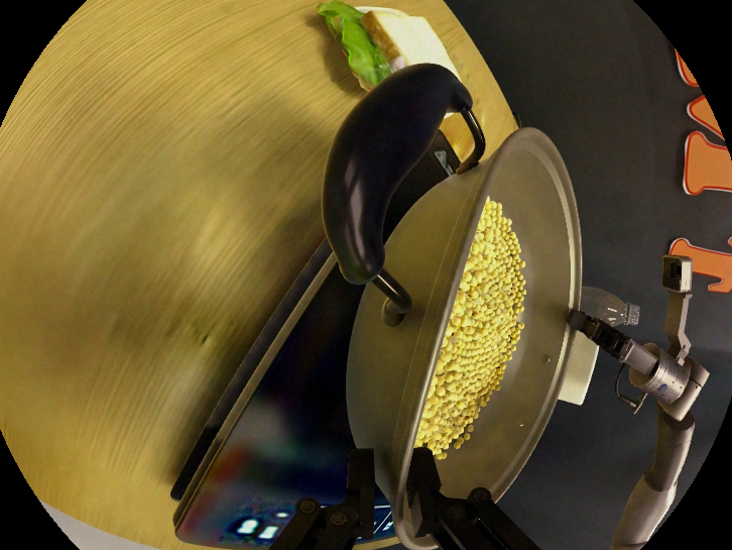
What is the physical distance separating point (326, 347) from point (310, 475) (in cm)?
9.1

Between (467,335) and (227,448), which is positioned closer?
(227,448)

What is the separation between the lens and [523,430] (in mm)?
209

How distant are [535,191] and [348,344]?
0.610ft

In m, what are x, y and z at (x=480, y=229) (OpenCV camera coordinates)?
(0.089, -0.035, 0.194)

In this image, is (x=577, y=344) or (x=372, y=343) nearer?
(x=372, y=343)

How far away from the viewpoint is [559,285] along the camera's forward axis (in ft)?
0.762

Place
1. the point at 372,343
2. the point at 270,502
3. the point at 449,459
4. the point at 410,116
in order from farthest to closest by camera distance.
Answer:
the point at 449,459 → the point at 270,502 → the point at 372,343 → the point at 410,116

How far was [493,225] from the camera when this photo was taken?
0.213m

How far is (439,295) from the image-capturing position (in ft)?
0.223

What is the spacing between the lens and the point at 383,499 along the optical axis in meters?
0.185

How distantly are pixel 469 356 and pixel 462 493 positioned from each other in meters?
0.120

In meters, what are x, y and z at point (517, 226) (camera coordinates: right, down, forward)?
(0.144, -0.046, 0.224)

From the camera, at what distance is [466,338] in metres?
0.203

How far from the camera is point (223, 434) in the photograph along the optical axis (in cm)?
11.1

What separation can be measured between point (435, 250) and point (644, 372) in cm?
33.0

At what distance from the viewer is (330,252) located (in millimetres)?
173
